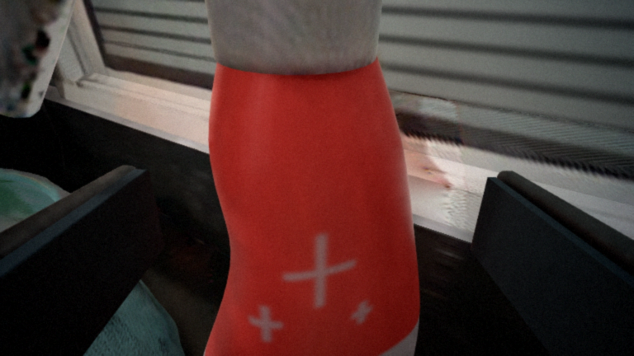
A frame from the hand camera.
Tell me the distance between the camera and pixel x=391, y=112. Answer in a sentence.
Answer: In this image, the depth of pixel x=391, y=112 is roughly 7 cm.
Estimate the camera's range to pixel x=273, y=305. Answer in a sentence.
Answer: Pixel x=273, y=305 sits 8 cm from the camera.
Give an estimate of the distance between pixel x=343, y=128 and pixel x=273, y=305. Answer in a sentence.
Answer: Between pixel x=343, y=128 and pixel x=273, y=305, the distance is 5 cm.
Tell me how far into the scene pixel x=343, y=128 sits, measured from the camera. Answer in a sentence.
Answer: The scene depth at pixel x=343, y=128 is 6 cm.
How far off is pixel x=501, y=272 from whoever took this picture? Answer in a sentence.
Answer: Measured from the camera, pixel x=501, y=272 is 7 cm away.
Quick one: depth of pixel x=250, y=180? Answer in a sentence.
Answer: The depth of pixel x=250, y=180 is 6 cm.
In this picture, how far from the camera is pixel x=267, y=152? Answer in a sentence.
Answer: Seen from the camera, pixel x=267, y=152 lies at a depth of 6 cm.
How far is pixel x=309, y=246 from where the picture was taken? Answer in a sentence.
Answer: In camera coordinates, pixel x=309, y=246 has a depth of 7 cm.
